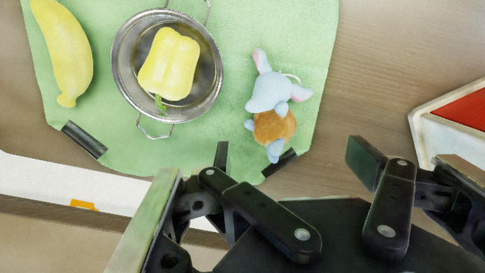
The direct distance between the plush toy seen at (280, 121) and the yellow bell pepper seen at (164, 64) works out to 115 mm.
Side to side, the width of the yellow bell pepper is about 44 mm.
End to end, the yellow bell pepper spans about 67 mm.
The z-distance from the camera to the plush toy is 222 mm.
